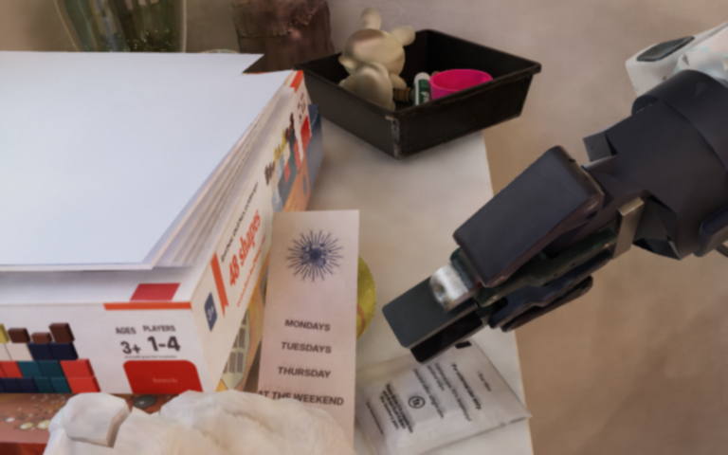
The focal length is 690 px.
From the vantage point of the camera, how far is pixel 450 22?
832 mm

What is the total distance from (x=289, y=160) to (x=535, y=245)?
0.697ft

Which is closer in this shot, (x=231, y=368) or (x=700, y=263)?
(x=231, y=368)

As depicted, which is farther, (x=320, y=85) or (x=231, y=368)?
(x=320, y=85)

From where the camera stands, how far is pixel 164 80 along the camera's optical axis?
0.449 meters

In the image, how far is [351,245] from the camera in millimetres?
363

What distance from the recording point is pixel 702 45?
1.034 ft

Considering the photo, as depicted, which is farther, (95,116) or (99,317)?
(95,116)

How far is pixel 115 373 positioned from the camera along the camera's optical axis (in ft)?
0.957

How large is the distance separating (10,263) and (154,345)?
0.063m

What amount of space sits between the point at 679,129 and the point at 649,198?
0.031 m

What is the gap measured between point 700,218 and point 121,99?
0.324 metres

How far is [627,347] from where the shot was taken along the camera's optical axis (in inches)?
42.33

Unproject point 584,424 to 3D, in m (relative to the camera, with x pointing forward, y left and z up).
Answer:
(1.171, -0.373, -0.333)

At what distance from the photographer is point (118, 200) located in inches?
12.00

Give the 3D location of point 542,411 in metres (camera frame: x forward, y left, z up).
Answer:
(1.163, -0.301, -0.310)

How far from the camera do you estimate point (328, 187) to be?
0.562 metres
